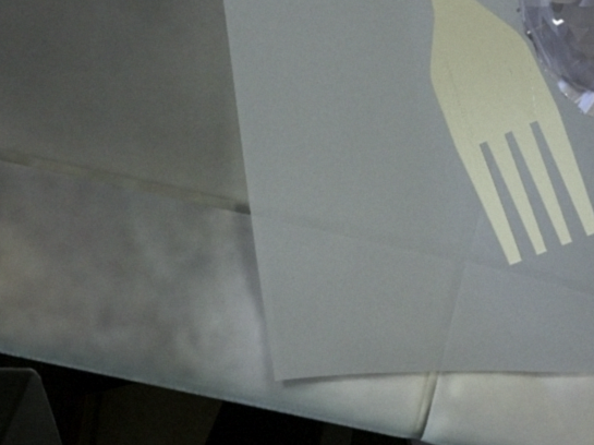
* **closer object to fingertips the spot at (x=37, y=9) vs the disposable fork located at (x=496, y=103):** the disposable fork located at (x=496, y=103)
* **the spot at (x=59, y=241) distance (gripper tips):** 16.9 cm
